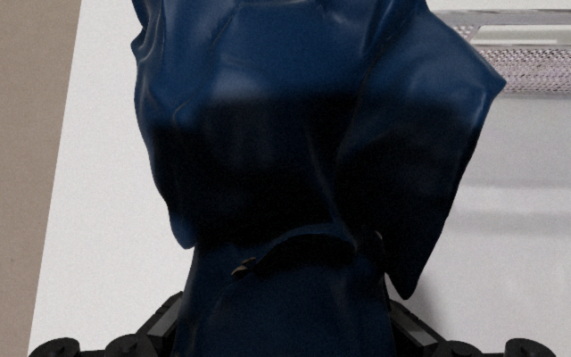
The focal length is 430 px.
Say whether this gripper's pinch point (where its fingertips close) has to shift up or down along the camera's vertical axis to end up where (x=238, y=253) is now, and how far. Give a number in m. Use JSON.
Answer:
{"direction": "up", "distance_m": 0.025}

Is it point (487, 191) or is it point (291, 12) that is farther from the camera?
point (487, 191)

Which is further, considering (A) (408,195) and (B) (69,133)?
(B) (69,133)

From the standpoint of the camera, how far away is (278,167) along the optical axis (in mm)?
111

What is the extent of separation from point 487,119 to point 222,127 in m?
0.343

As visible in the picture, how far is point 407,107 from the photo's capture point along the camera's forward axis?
11.0cm

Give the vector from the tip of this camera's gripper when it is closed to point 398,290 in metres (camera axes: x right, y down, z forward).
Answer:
(0.033, -0.014, -0.041)

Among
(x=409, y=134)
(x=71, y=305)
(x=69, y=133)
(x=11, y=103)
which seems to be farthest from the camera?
(x=11, y=103)

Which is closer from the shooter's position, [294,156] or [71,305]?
[294,156]

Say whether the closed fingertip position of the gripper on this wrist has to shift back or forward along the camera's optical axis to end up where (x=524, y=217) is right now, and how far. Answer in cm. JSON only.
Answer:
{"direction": "forward", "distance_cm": 20.4}

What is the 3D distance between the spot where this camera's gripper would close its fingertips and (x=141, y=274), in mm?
243

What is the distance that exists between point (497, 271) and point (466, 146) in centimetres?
29.7

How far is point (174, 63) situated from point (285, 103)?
32 mm

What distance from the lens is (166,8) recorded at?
4.54 inches

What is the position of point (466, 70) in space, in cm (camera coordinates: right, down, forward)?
(4.6, -2.7, 11.0)

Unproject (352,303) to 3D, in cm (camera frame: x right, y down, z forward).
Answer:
(1.9, 3.5, 12.1)

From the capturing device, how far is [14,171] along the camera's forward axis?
1.182m

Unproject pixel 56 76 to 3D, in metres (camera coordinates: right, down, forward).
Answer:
(-0.657, -0.293, 1.240)

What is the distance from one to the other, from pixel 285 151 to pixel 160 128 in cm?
3.7

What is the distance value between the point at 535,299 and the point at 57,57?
4.351 feet

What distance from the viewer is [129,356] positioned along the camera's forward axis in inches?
4.48

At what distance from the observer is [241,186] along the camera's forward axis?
114 millimetres

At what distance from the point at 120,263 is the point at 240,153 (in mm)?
302

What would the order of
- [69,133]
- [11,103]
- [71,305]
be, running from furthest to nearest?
[11,103] > [69,133] > [71,305]

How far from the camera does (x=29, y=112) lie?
121.8 cm

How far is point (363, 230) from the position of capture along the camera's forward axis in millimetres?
133

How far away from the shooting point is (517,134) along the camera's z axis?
38.4 centimetres
